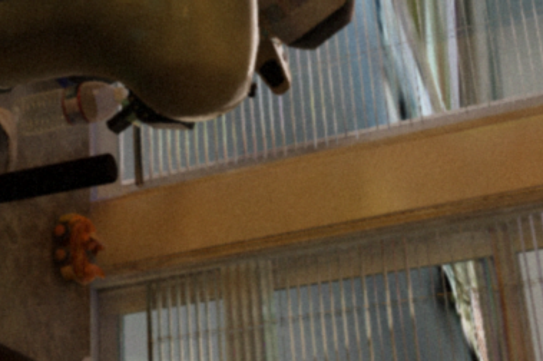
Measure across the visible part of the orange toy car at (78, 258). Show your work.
Physical size ≈ 12.3 cm
Edge pixels: (78, 213), (78, 286)
Size in pixels = 286 - 213 = 73 px
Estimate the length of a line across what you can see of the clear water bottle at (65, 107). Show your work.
Physical size ≈ 6.2 cm
Edge pixels: (61, 89), (70, 127)
Size in pixels = √((70 - 61)² + (127 - 89)²) = 39 px
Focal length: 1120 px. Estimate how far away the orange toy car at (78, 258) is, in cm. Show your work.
Distance = focal length · physical size / size in pixels = 1120 · 12.3 / 73 = 188.7 cm
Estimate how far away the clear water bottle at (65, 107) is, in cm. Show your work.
Distance = focal length · physical size / size in pixels = 1120 · 6.2 / 39 = 178.1 cm
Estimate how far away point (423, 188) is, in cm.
189.5
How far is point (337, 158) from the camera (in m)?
1.978
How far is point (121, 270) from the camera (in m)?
2.096
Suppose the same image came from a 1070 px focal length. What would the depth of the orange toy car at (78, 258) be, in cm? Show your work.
Distance = focal length · physical size / size in pixels = 1070 · 12.3 / 73 = 180.3 cm
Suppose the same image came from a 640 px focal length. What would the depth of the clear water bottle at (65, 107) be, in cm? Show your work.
Distance = focal length · physical size / size in pixels = 640 · 6.2 / 39 = 101.7 cm
